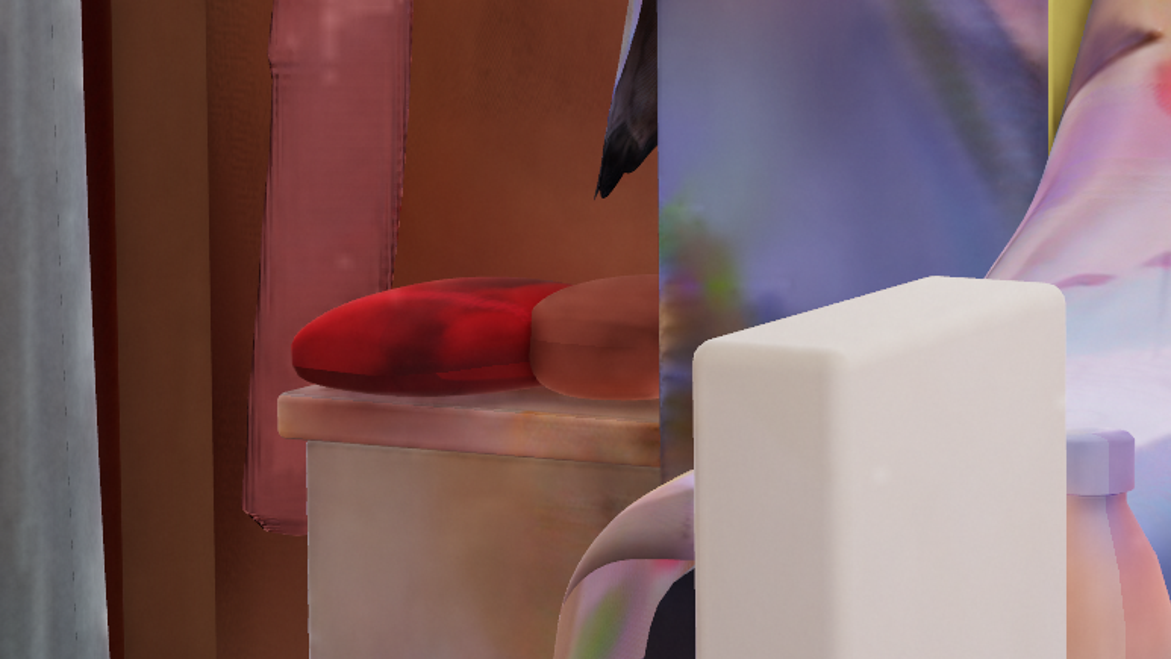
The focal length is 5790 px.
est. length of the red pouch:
0.15 m
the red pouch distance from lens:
3.57 m
